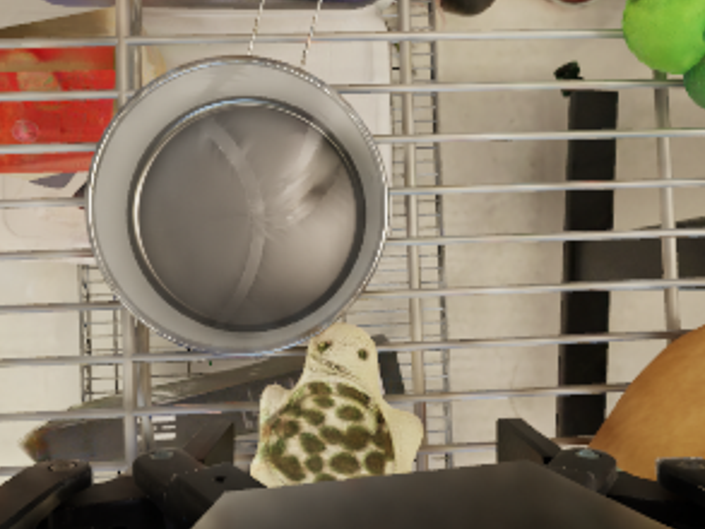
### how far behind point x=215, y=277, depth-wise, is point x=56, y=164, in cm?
about 21.7 cm

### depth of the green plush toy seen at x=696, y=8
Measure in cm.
about 19.0 cm

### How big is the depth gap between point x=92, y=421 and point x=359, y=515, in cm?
about 61.2 cm

